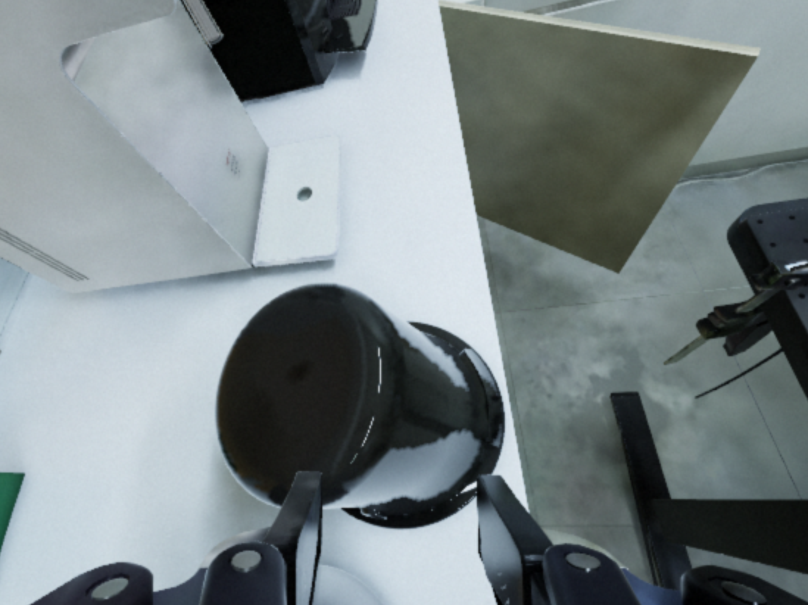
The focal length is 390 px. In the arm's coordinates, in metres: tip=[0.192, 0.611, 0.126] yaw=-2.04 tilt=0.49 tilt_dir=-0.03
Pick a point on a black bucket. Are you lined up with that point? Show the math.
Black bucket: at (303, 384)
Where the gripper would land: (448, 499)
Offset right in the image ≈ -0.064 m
Offset up in the image ≈ 0.055 m
Image right, in the arm's axes = (cos(yaw), sin(yaw)) = (cos(-2.04), sin(-2.04)) = (-0.452, -0.892)
Image up, in the arm's axes = (-sin(yaw), cos(yaw)) = (0.892, -0.452)
Move = offset right * image right + offset up * image up = -0.064 * (-0.452, -0.892) + 0.055 * (0.892, -0.452) = (0.078, 0.032) m
Goal = tip + move = (0.192, 0.611) + (0.078, 0.032) = (0.270, 0.643) m
Length of the move = sqrt(0.078^2 + 0.032^2) = 0.084 m
Lined up (within 0.02 m)? 0.084 >= 0.02, so no
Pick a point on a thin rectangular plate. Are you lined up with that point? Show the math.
Thin rectangular plate: at (306, 258)
Where the gripper would land: (448, 499)
Offset right in the image ≈ -0.127 m
Offset up in the image ≈ 0.224 m
Image right, in the arm's axes = (cos(yaw), sin(yaw)) = (cos(-2.04), sin(-2.04)) = (-0.452, -0.892)
Image up, in the arm's axes = (-sin(yaw), cos(yaw)) = (0.892, -0.452)
Move = offset right * image right + offset up * image up = -0.127 * (-0.452, -0.892) + 0.224 * (0.892, -0.452) = (0.257, 0.012) m
Goal = tip + move = (0.192, 0.611) + (0.257, 0.012) = (0.449, 0.623) m
Length of the move = sqrt(0.257^2 + 0.012^2) = 0.257 m
Lined up (within 0.02 m)? 0.257 >= 0.02, so no
